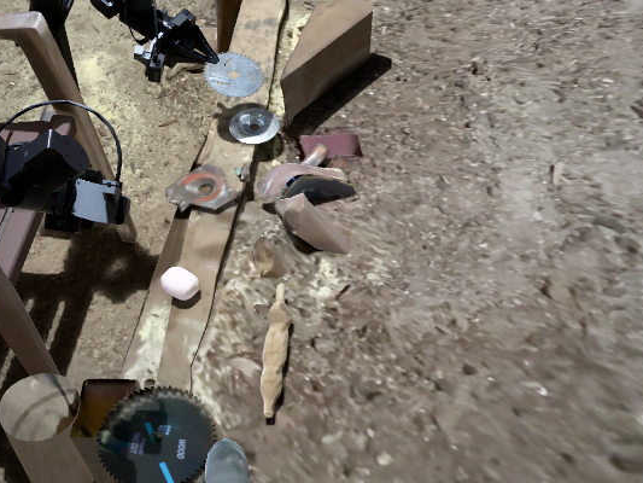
> What distance is there between the surface at (x=25, y=170) and the circular saw blade at (x=238, y=86)? Answer in a sentence.
From the surface at (x=25, y=170) to the circular saw blade at (x=238, y=86) it is 0.63m.
> Looking at this photo, what's the depth of the brown timber beam at (x=182, y=337)? Answer in a sentence.
By my estimate, the brown timber beam at (x=182, y=337) is 1.75m from the camera.
> What distance is there between the brown timber beam at (x=182, y=337) and the brown wooden block at (x=323, y=33)? Answer in a sentence.
The vector from the brown timber beam at (x=182, y=337) to the brown wooden block at (x=323, y=33) has a length of 0.69m.
> Depth to the circular saw blade at (x=238, y=86), please. Answer in a sentence.
The depth of the circular saw blade at (x=238, y=86) is 2.00m.
